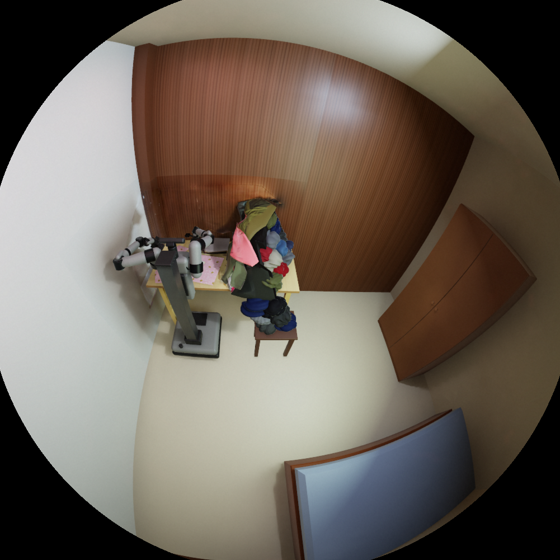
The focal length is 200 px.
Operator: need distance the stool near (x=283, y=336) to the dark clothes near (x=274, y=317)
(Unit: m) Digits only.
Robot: 0.23
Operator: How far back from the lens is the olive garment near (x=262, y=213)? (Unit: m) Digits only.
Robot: 1.65
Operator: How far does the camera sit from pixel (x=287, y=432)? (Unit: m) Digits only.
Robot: 1.50
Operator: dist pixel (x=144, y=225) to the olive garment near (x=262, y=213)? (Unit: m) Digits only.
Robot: 1.11
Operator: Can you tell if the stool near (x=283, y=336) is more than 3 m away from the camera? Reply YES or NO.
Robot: NO
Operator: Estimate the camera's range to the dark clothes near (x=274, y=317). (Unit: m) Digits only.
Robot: 1.60
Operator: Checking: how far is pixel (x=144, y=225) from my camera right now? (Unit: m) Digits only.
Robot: 1.55
